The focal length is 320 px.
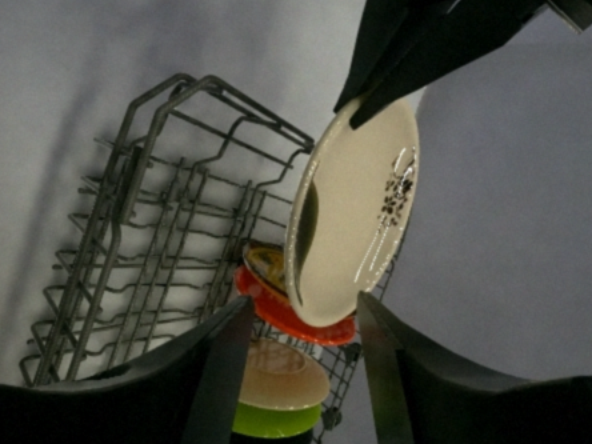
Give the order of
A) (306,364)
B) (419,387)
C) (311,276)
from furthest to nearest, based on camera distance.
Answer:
1. (306,364)
2. (311,276)
3. (419,387)

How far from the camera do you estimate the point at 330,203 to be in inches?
7.50

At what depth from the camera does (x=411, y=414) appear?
0.235 ft

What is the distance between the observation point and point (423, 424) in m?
0.068

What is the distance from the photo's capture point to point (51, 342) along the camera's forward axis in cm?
20.8

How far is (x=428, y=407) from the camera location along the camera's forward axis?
64 millimetres

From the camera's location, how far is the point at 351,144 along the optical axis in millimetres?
188

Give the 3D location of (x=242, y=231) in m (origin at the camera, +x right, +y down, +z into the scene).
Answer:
(-0.060, 0.010, 0.367)

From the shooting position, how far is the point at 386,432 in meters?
0.096

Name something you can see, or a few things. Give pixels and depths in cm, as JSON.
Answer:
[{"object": "beige plate", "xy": [354, 224], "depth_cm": 22.4}, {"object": "grey wire dish rack", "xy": [120, 194], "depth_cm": 18.4}]

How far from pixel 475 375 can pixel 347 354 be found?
1.753ft

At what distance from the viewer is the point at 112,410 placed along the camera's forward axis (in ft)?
0.183

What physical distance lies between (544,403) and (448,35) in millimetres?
122

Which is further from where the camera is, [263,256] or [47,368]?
[263,256]

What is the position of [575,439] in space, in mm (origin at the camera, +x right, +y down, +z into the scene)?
(25, 19, 28)

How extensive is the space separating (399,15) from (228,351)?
0.453 feet

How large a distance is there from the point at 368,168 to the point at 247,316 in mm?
132

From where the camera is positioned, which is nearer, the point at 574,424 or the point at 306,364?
the point at 574,424
